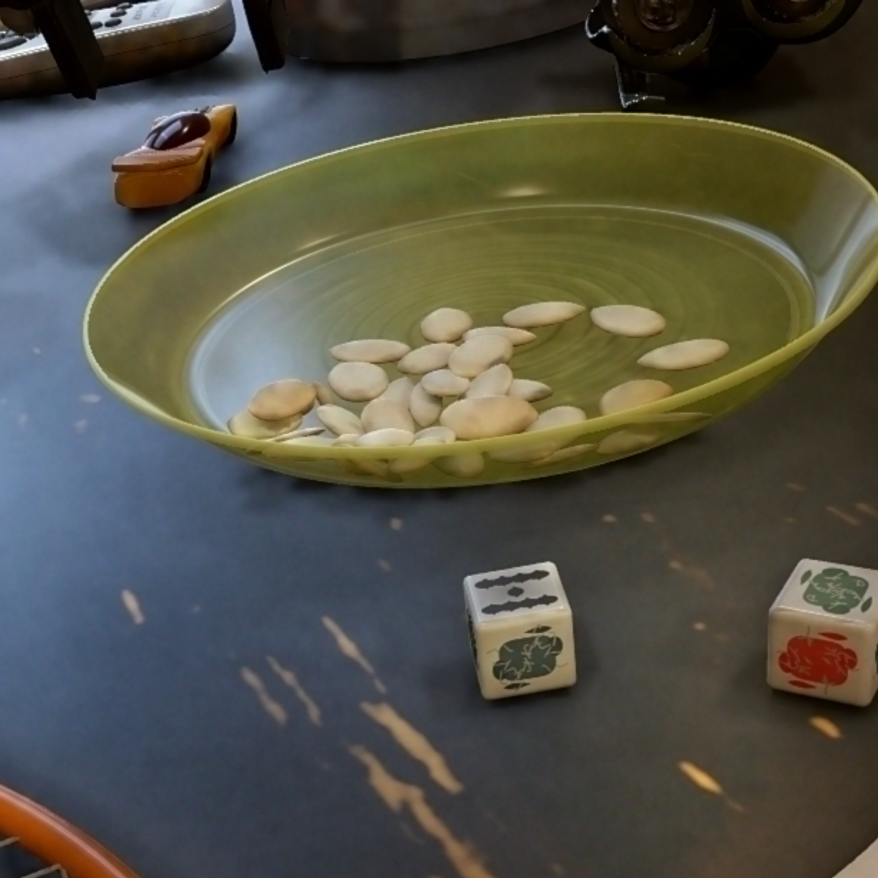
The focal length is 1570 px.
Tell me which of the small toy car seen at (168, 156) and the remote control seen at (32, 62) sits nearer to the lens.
small toy car

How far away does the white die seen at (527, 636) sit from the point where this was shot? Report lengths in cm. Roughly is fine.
25

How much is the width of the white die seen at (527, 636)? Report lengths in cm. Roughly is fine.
2

